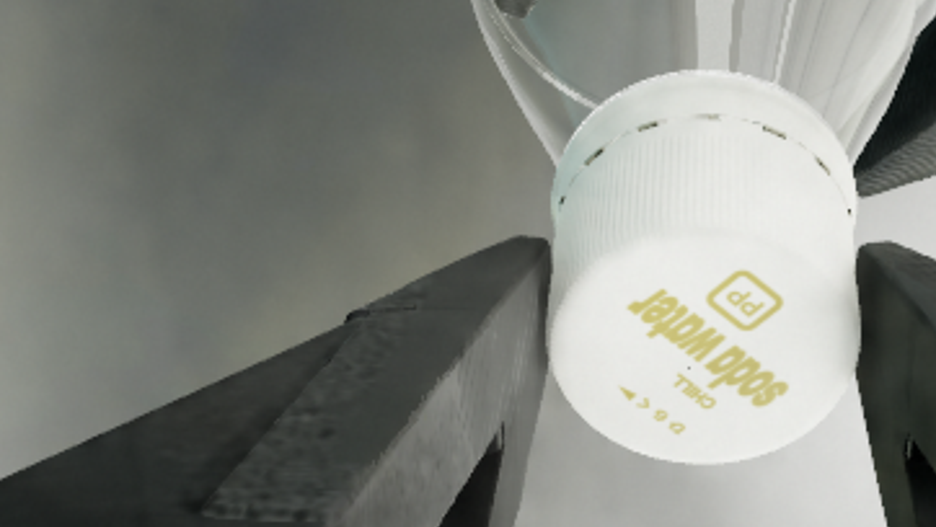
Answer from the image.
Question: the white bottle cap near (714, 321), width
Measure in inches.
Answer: 1.1 inches

